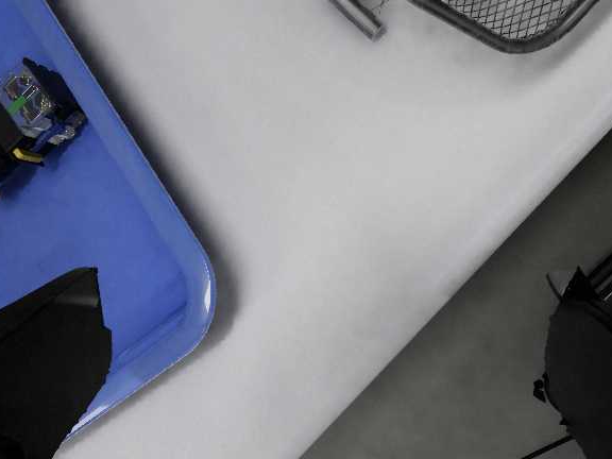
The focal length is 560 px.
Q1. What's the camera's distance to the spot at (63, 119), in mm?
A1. The distance from the camera to the spot at (63, 119) is 286mm.

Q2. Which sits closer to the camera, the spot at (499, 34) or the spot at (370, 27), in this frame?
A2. Depth-wise, of the spot at (499, 34) and the spot at (370, 27), the nearer is the spot at (499, 34).

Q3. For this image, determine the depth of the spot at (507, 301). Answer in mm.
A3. The distance between the lens and the spot at (507, 301) is 961mm.

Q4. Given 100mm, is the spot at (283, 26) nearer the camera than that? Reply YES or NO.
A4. NO

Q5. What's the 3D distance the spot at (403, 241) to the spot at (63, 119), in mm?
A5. A string stretched from the spot at (403, 241) to the spot at (63, 119) would measure 182mm.

